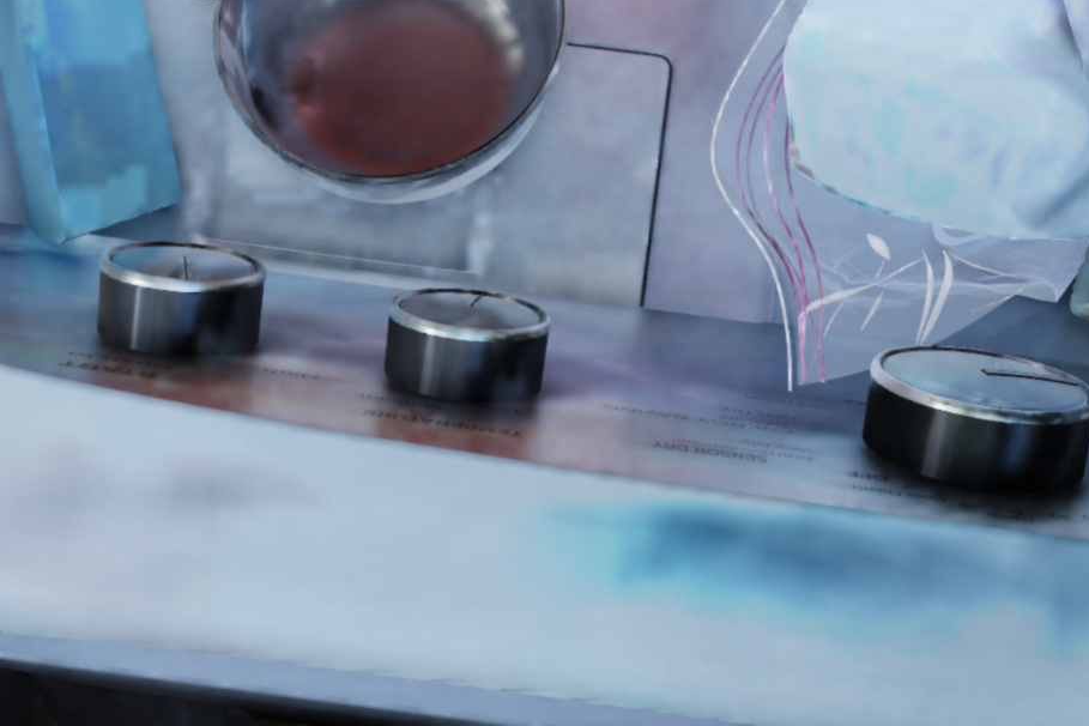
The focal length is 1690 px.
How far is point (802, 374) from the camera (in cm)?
49.6
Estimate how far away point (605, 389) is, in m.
0.507
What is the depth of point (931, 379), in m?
0.477
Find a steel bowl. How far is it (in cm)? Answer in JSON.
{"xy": [465, 32], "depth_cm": 64.2}
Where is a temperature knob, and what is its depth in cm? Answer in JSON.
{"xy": [469, 324], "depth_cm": 47.8}
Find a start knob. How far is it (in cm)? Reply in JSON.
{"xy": [227, 306], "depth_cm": 48.3}
